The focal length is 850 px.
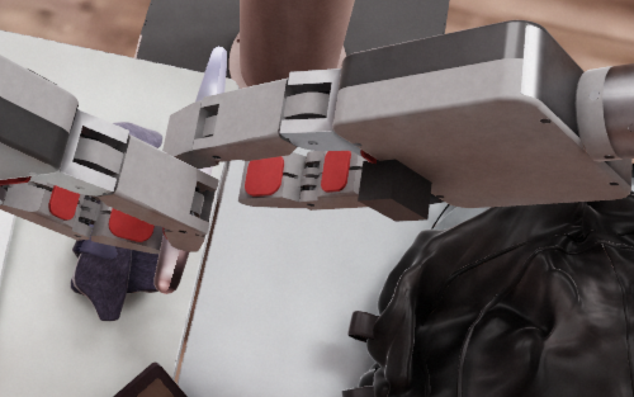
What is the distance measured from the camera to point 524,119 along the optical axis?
1.307 ft

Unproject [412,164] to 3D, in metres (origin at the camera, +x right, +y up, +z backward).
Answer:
(0.053, 0.019, -0.478)

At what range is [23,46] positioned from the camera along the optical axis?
32.39 inches

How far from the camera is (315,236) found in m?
0.801

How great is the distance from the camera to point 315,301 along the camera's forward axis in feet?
2.575

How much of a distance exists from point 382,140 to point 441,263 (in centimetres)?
31.6

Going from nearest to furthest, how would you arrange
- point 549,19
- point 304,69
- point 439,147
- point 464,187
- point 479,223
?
point 439,147 < point 464,187 < point 479,223 < point 304,69 < point 549,19

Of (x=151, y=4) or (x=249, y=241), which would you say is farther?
(x=151, y=4)

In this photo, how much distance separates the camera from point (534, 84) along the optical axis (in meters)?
0.383

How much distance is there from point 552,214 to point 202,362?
13.10 inches

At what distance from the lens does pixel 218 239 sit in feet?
2.599

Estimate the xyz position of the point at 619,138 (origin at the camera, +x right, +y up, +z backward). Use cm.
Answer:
(14.2, 2.8, -40.7)

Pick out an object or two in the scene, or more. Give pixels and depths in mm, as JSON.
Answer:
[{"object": "long slim metallic rod", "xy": [170, 265], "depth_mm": 579}]

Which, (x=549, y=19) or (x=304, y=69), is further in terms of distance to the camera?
(x=549, y=19)

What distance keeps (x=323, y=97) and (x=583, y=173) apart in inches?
5.64

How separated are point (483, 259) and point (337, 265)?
0.443 feet

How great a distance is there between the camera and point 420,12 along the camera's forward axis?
1.433 meters

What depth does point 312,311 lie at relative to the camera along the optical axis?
0.782 meters
